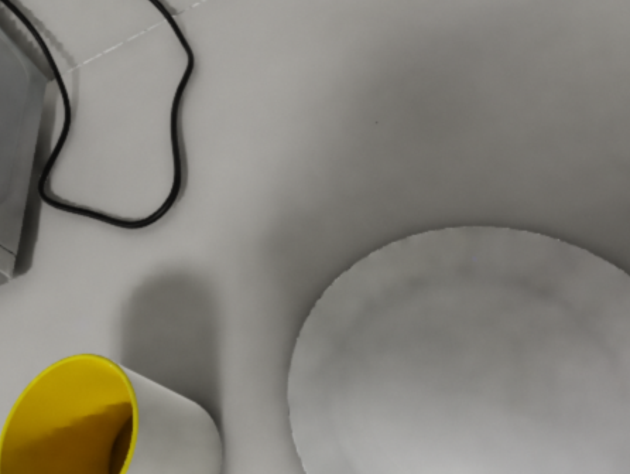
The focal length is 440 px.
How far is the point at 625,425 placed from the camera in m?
0.219

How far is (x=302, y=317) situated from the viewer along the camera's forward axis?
289 mm

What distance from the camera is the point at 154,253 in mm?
350

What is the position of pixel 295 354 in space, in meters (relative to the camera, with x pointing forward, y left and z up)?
(0.255, 0.016, -0.074)

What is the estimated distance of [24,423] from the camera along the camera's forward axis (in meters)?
0.193

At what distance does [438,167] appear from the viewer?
1.087 feet

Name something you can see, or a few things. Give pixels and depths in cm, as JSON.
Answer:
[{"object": "white plate", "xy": [461, 348], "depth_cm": 25.4}, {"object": "white mug", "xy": [64, 469], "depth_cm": 20.9}]

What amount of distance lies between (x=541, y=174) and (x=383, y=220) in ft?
0.317

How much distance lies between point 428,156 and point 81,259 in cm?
30.0

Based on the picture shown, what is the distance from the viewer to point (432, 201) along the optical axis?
1.039 feet

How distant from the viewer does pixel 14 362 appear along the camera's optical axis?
321 mm

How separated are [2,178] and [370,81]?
34.0 cm

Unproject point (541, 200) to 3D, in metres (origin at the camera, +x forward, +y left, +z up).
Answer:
(0.300, -0.130, 0.015)

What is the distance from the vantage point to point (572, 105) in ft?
1.096
